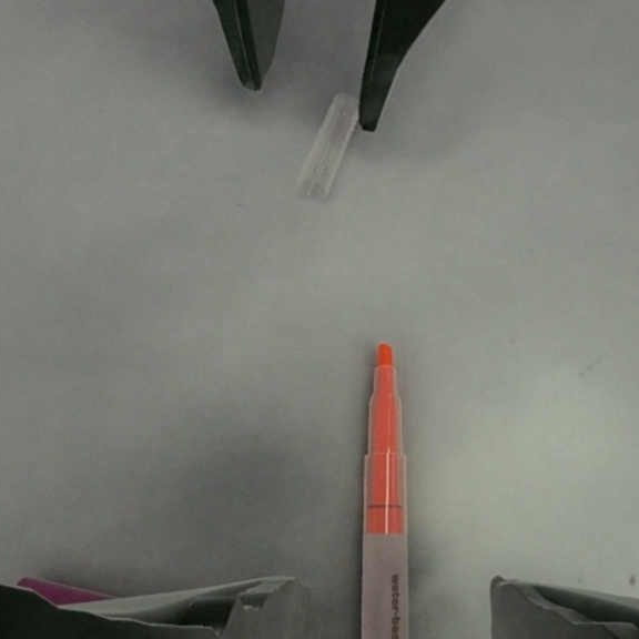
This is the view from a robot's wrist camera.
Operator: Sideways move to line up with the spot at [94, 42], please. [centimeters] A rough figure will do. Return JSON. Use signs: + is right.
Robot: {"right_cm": -10}
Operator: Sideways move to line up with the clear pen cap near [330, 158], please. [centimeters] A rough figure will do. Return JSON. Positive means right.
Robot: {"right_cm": -2}
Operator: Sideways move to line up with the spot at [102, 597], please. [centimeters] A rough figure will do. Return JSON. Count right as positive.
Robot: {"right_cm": -6}
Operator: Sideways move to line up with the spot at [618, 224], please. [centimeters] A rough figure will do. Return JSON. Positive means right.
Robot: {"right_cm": 7}
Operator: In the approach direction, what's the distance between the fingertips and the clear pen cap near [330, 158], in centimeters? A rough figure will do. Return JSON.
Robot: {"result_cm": 9}
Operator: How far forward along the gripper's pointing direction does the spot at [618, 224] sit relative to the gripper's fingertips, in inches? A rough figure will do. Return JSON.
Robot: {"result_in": 3}
